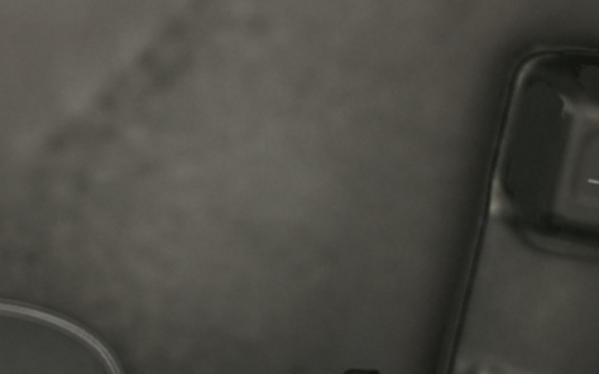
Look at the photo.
Looking at this photo, what's the depth of pixel (x=277, y=325)?
Its depth is about 26.3 cm.
distance from camera to the dark grey bar at pixel (x=530, y=289)?
Approximately 23.1 cm.
What's the camera's distance to pixel (x=521, y=132)?
Close to 22.4 cm.
does pixel (x=120, y=75) sit further than 11 cm away from the lens
True or false?
True.
What distance separates pixel (x=521, y=132) from pixel (x=369, y=18)?
approx 4.6 cm
What distance separates pixel (x=369, y=18) from the camera?
About 23.7 cm.
How far away from the viewer does pixel (x=388, y=33) sit?
23.7 cm.
Where along the depth axis is pixel (x=235, y=272), counting from the camera?
25.9 cm.
